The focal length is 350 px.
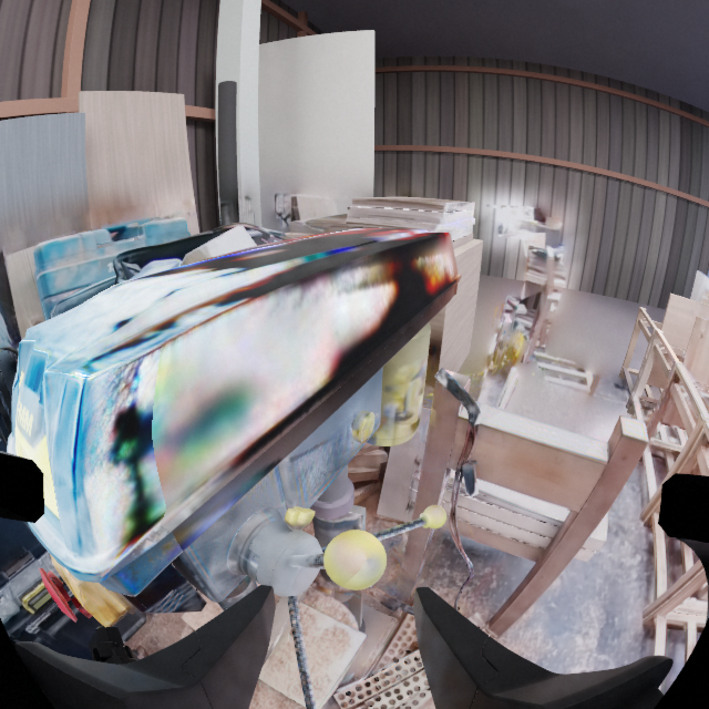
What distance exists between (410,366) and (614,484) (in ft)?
1.217

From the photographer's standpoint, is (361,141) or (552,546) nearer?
(552,546)

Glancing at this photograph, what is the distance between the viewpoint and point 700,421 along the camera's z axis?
29.16 inches

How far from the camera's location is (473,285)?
128.0 centimetres

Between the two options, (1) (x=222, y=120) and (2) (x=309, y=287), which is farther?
(1) (x=222, y=120)

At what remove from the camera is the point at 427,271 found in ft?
1.203

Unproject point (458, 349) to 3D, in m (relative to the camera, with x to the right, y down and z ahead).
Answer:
(0.382, -0.018, 1.264)

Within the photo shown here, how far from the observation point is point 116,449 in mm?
105

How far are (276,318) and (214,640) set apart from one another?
14.6cm

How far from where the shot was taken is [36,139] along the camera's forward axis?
1.783 feet

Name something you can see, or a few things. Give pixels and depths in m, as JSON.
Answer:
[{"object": "feed handle", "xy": [281, 545], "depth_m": 0.237}, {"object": "perforated strip", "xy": [346, 699], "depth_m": 0.527}, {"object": "plank", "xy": [489, 511], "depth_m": 0.622}, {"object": "wooden furniture", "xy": [572, 483], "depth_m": 0.444}]

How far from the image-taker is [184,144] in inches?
41.35

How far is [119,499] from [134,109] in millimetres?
1323

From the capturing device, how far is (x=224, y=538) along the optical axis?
230 millimetres

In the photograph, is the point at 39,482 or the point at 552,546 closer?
the point at 39,482

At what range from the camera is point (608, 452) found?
1.372 ft

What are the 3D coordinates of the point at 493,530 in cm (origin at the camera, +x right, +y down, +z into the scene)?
(28.9, 36.5, 63.2)

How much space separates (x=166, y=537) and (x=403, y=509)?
3.632 feet
